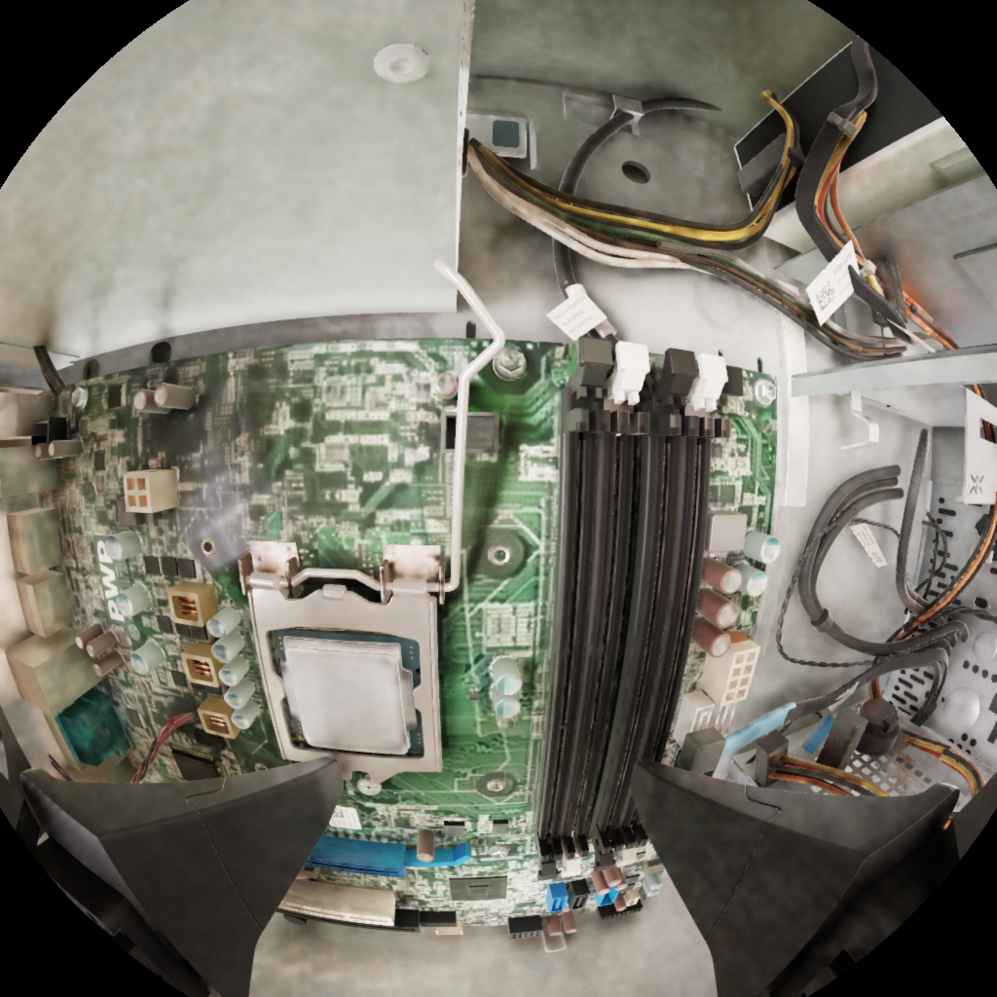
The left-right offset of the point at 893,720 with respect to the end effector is 178 millimetres right.
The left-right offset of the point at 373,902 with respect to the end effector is 47 millimetres left.
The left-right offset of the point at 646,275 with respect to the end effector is 45 millimetres right.
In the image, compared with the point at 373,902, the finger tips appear higher.
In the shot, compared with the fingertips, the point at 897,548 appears higher.
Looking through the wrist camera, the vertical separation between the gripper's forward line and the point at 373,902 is 87 millimetres down.
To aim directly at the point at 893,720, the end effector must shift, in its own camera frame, down.
